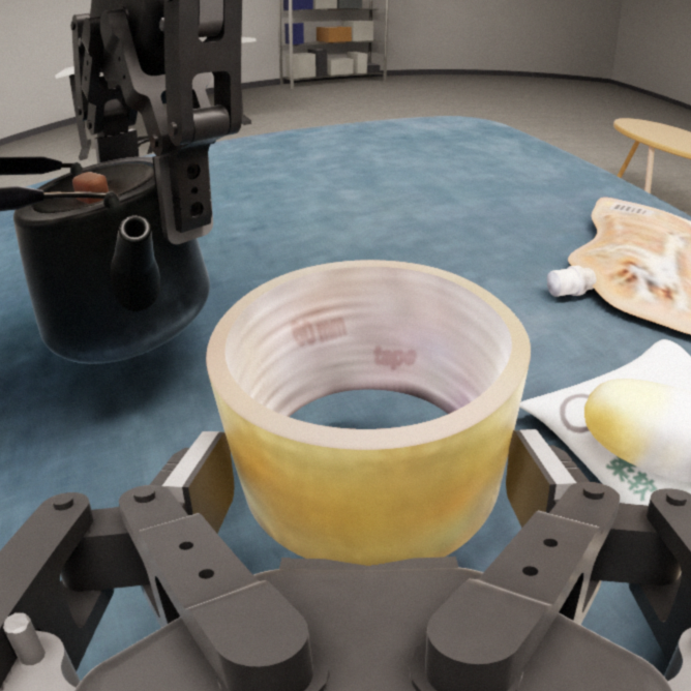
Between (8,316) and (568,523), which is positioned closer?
(568,523)

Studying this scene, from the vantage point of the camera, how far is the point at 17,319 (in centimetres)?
30.8

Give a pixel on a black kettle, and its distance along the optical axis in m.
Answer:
(100, 260), 0.189 m

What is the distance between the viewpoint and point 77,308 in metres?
0.196

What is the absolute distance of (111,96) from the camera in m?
0.218

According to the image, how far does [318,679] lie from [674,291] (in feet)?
1.050

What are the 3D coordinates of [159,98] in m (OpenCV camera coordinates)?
(-0.072, -0.092, 0.173)

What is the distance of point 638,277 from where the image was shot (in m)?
0.292

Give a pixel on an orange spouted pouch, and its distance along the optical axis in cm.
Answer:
(667, 284), 28.6 cm

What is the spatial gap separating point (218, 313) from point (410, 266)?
0.520 ft

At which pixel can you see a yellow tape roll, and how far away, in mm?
(308, 470), 118 mm

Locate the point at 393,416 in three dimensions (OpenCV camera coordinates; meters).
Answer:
(0.021, 0.031, 0.227)

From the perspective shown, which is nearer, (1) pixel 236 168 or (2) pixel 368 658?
(2) pixel 368 658

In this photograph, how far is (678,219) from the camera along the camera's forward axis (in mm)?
366

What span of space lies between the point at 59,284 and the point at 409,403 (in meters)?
0.161

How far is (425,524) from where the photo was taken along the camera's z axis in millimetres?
131

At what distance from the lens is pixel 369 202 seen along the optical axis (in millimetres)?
428

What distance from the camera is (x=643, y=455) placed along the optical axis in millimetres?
163

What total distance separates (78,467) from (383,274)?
157 mm

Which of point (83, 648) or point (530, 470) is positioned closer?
point (83, 648)
